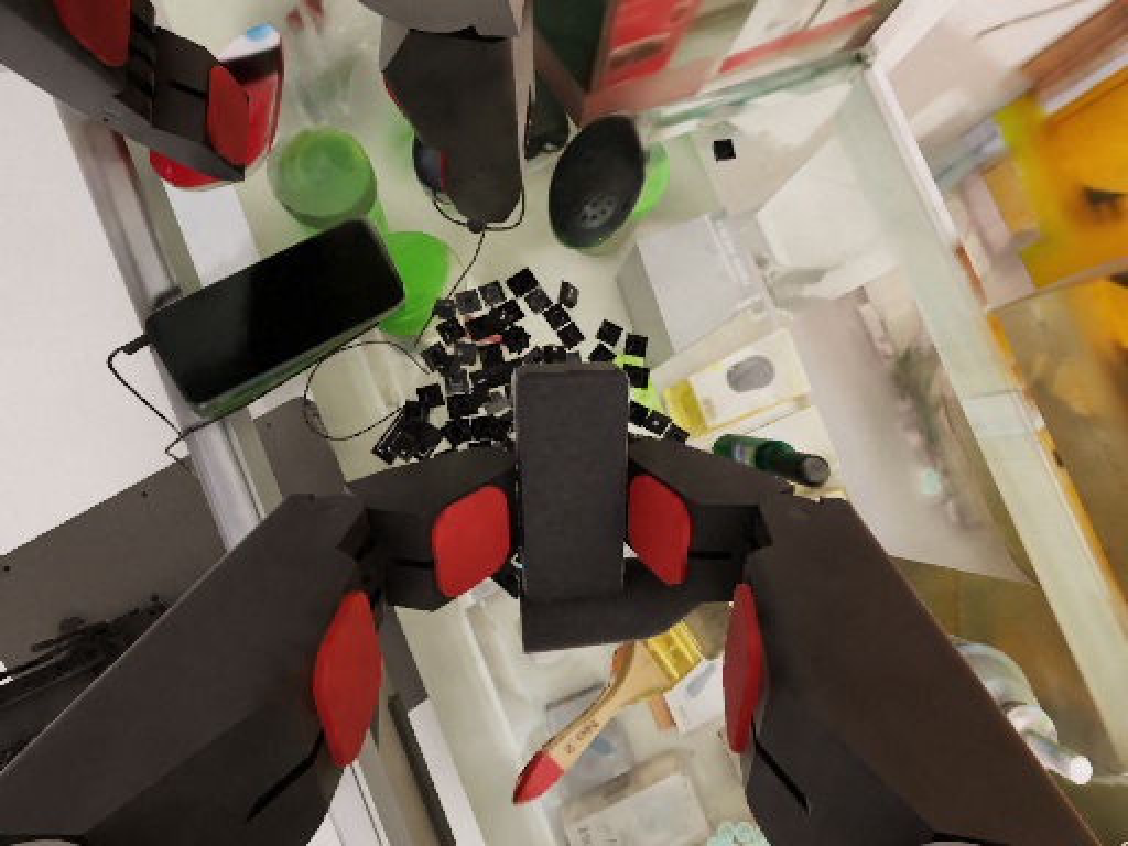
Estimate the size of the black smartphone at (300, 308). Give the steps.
Real size ≈ 17.0 cm
Edges: (168, 372), (394, 264)
Size in pixels = √((394 - 168)² + (372 - 264)²) = 250 px
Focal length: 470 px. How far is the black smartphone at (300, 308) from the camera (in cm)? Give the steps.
Distance from the camera = focal length × real size / size in pixels = 470 × 17.0 / 250 = 32.0 cm
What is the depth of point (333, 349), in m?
0.348
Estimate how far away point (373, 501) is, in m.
0.144
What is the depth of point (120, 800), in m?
0.067
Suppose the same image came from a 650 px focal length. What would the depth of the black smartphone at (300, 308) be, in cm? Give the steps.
Distance from the camera = focal length × real size / size in pixels = 650 × 17.0 / 250 = 44.2 cm
